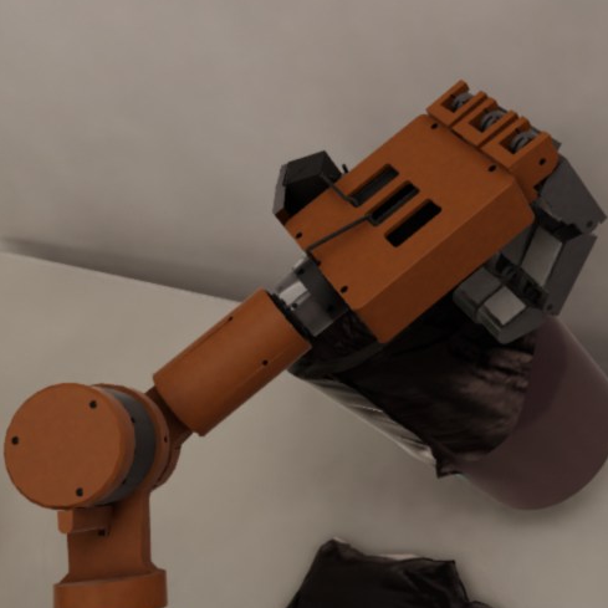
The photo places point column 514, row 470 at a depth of 778 millimetres.
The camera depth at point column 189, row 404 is 567 millimetres.
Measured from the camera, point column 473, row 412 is 721 millimetres away.
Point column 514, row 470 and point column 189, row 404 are 335 millimetres apart.
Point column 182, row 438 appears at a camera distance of 589 millimetres.
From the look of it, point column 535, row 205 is 625 millimetres from the camera.
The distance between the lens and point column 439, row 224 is 540 millimetres.
